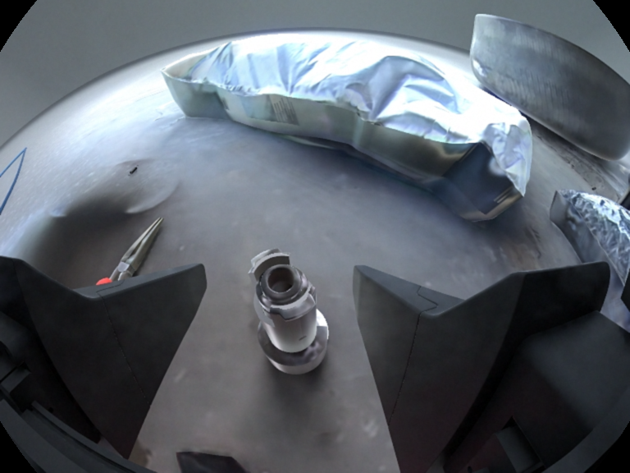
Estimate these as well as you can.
Relative to the camera, the spot at pixel (x=247, y=282) sits at a depth of 202 mm.
From the lens, the white sack located at (x=486, y=135) is about 182 mm away.
The depth of the red pliers located at (x=125, y=268) is 192 mm.
The spot at pixel (x=445, y=130) appears at a camera distance of 211 mm.
